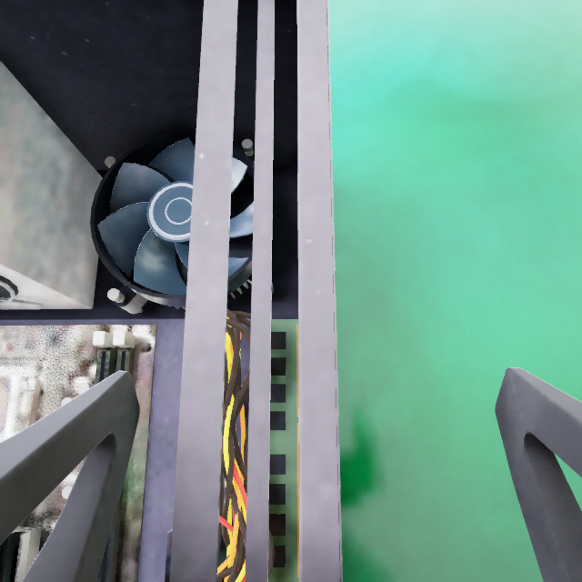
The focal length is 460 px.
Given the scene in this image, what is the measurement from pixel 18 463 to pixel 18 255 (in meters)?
0.157

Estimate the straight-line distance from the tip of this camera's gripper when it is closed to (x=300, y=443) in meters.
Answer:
0.015

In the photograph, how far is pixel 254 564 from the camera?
0.102 m

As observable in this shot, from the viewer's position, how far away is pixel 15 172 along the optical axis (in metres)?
0.199

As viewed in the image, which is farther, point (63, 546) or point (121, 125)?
point (121, 125)

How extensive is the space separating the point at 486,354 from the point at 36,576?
255 mm

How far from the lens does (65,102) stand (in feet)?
0.754

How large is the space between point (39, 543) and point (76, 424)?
0.669ft

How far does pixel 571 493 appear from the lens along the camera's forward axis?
9.3cm

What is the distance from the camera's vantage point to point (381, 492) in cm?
26.3

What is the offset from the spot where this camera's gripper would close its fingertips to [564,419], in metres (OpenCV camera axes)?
(0.044, -0.001, -0.029)

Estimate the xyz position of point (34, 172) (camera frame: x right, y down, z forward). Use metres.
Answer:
(-0.118, -0.055, 0.213)

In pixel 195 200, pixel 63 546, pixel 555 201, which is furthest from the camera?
pixel 555 201

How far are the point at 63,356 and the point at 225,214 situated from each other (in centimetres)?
18.9

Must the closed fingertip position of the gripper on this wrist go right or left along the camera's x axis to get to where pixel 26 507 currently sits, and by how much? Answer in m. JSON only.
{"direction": "left", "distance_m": 0.047}

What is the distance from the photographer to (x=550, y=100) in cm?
32.4

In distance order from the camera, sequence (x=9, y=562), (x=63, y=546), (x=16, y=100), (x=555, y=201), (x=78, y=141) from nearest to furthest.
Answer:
(x=63, y=546), (x=16, y=100), (x=9, y=562), (x=78, y=141), (x=555, y=201)

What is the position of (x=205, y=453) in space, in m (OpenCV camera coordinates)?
(-0.020, 0.037, 0.106)

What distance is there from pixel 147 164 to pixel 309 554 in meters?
0.224

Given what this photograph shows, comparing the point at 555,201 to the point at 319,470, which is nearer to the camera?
the point at 319,470

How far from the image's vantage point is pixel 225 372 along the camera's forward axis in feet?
0.710

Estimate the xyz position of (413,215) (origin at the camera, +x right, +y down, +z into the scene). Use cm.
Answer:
(8.1, -4.9, 30.5)

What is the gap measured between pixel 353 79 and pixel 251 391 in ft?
0.948

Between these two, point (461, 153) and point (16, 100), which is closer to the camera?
point (16, 100)

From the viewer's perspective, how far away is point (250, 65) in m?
0.205

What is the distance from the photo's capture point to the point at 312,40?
0.130 metres

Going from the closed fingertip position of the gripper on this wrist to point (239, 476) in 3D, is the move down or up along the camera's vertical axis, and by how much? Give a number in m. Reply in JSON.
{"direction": "down", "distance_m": 0.063}
